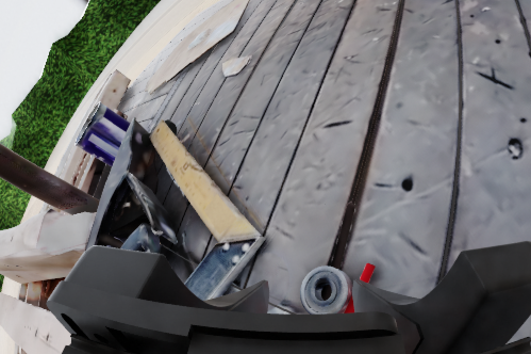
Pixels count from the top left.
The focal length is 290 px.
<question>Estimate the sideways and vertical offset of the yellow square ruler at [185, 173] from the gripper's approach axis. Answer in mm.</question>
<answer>left: 156 millimeters, down: 47 millimeters</answer>
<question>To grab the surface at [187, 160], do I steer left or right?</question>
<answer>left</answer>
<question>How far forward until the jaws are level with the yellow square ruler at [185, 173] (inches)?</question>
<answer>~8.0 inches</answer>
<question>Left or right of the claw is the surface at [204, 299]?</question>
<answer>left</answer>
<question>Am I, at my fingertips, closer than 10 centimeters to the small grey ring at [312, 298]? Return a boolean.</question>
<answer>true</answer>
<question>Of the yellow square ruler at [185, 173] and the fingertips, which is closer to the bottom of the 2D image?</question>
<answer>the fingertips</answer>
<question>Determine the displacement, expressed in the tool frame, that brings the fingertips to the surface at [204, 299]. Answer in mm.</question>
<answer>left: 98 millimeters, down: 100 millimeters, forward: 56 millimeters</answer>
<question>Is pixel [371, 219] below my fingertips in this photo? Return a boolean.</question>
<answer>false</answer>
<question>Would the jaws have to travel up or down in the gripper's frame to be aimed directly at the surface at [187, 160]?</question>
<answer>down</answer>
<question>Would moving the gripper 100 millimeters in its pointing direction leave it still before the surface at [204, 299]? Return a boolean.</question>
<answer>false</answer>
